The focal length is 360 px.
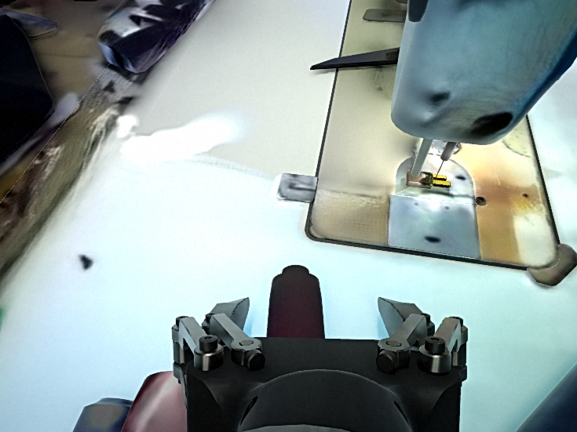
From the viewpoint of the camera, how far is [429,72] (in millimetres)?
191

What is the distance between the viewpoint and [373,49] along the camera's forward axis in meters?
0.42

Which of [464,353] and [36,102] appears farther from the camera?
[36,102]

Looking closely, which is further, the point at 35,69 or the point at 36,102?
the point at 35,69

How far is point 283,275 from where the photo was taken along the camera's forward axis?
231mm

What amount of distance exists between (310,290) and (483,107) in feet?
0.47

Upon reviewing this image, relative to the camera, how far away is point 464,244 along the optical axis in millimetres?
270

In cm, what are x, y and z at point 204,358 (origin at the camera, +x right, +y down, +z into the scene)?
(-2.8, 4.8, 11.9)

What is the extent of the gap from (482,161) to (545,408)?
7.91 inches

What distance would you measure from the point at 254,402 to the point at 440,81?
17.8 cm

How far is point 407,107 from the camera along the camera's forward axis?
214 mm

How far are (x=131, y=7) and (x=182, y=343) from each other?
46.3 centimetres

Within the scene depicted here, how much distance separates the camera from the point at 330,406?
7.9cm

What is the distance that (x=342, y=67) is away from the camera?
15.58 inches

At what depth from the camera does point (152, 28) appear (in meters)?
0.43

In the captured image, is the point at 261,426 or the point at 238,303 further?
the point at 238,303

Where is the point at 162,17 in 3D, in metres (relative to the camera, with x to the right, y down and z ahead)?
(-0.157, -0.248, 0.446)

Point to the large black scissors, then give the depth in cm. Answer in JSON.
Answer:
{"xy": [363, 61], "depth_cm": 39.0}
